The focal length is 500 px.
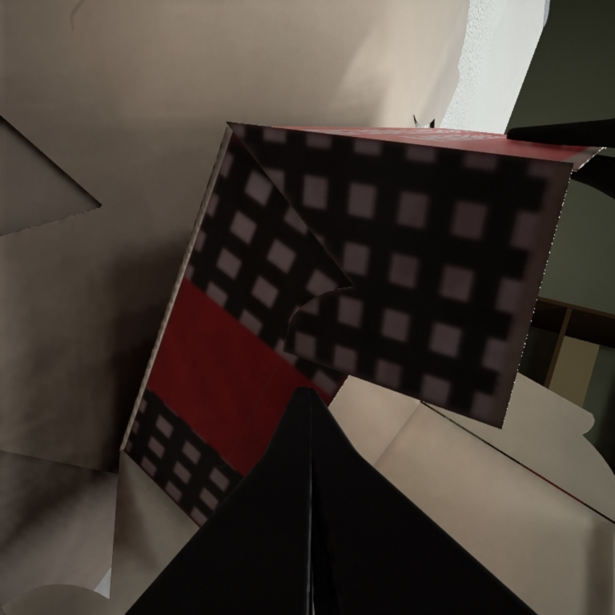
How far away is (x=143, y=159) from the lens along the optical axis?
16.8cm

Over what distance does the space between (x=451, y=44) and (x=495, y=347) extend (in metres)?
0.374

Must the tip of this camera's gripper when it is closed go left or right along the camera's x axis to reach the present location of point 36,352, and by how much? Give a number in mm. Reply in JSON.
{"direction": "left", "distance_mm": 82}

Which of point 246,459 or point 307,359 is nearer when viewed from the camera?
point 307,359

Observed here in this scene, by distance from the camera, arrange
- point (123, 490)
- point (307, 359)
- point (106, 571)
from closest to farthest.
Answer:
1. point (307, 359)
2. point (123, 490)
3. point (106, 571)

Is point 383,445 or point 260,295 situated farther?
point 383,445

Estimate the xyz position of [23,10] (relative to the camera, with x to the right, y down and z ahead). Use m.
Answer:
(-0.070, -0.074, 0.124)

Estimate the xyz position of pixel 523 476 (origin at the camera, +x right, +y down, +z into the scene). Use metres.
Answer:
(0.127, 0.099, 0.294)

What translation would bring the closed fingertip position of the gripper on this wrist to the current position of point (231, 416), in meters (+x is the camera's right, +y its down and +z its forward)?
(-0.023, 0.010, 0.039)

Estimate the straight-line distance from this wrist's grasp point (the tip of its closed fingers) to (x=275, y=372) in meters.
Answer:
0.026

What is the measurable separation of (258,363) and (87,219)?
0.232ft

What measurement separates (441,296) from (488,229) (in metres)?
0.017

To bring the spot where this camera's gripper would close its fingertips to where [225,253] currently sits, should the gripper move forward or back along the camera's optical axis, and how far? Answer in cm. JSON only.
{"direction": "forward", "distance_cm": 2.1}

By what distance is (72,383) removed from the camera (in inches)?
6.58

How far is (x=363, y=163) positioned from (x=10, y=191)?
0.096 meters

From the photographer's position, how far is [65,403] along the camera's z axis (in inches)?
6.57

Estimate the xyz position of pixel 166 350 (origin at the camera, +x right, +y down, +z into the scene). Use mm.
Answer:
(-45, 14, 162)

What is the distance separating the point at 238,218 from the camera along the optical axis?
131 mm

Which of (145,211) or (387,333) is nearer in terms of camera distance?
(387,333)

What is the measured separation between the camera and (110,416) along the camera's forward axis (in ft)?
0.611

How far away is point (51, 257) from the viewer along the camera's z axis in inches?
5.85

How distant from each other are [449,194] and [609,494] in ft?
0.900

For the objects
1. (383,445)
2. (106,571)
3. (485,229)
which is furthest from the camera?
(383,445)

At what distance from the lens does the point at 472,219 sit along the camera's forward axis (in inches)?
3.89

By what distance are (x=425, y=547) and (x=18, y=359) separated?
13.5cm

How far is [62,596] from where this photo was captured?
15.1cm

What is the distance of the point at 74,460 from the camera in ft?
0.580
